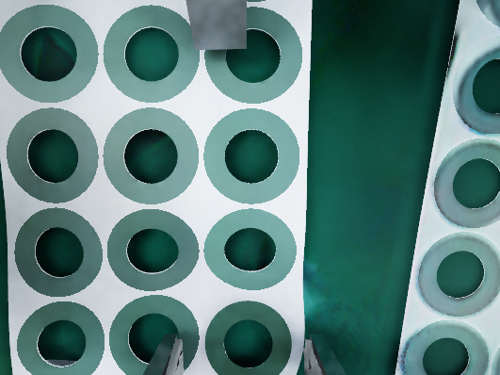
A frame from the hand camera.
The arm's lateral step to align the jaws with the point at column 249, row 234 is 0.2 centimeters right.
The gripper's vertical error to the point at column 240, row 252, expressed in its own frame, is 3.6 centimeters up.
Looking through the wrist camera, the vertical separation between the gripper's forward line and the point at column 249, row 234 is 4.3 centimeters up.
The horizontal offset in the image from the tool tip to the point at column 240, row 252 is 0.1 centimeters left.
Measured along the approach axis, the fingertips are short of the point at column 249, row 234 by 0.6 centimeters.
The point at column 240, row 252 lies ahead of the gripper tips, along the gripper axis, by 0.6 centimeters.
